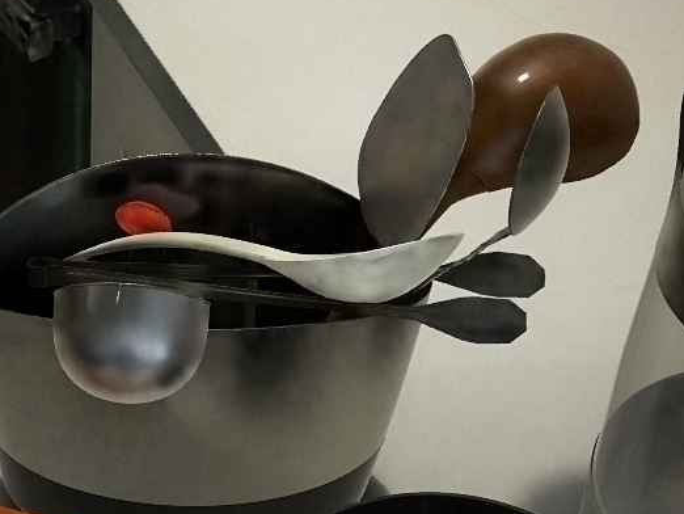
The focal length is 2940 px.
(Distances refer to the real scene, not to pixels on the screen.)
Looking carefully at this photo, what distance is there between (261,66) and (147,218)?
318mm

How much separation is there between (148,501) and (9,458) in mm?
70

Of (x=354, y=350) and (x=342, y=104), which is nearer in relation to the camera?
(x=354, y=350)

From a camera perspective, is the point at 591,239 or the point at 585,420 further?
the point at 591,239

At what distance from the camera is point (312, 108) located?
161.6 cm

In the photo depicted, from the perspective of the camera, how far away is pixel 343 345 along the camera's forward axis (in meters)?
1.285

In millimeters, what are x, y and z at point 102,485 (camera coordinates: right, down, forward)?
(-109, 104, 1334)

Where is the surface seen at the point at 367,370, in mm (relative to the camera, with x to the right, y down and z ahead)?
(11, 50, 1308)

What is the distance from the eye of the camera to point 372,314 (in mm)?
1281

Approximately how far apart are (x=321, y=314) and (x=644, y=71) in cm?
37.2

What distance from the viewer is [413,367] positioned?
147.4 centimetres

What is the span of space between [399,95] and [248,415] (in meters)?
0.158

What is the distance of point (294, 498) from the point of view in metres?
1.352

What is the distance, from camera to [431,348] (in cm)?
148.6

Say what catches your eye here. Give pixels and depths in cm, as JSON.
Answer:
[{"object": "white spoon", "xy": [334, 274], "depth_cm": 126.3}, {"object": "steel ladle", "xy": [95, 337], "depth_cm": 116.8}, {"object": "dark grey metal utensil", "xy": [401, 159], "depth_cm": 130.6}, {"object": "serving spoon", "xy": [544, 148], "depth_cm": 123.0}]

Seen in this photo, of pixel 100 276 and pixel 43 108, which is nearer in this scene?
pixel 100 276

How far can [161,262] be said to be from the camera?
53.72 inches

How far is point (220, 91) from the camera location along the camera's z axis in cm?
162.0
